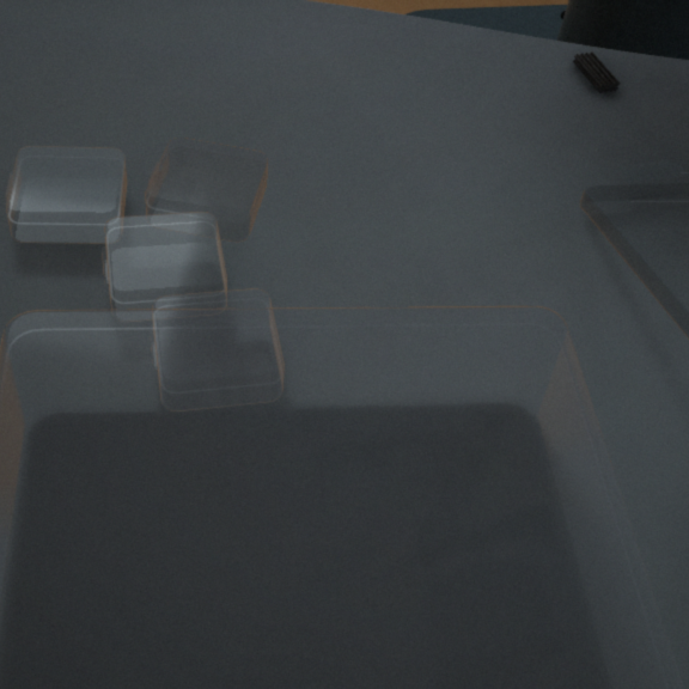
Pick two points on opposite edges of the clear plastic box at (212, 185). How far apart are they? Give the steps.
Actual span ~ 5.6 cm
Endpoints: (154, 166), (261, 202)
Apparent span = sqrt((261 - 154)**2 + (202 - 166)**2) = 113 px
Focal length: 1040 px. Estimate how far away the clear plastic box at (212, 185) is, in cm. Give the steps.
Depth = focal length * actual span / apparent span = 1040 * 5.6 / 113 = 51.5 cm
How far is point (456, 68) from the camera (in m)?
0.647
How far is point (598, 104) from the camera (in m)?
0.637
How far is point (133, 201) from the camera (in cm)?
53.4
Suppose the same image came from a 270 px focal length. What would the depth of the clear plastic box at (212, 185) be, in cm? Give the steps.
Depth = focal length * actual span / apparent span = 270 * 5.6 / 113 = 13.4 cm
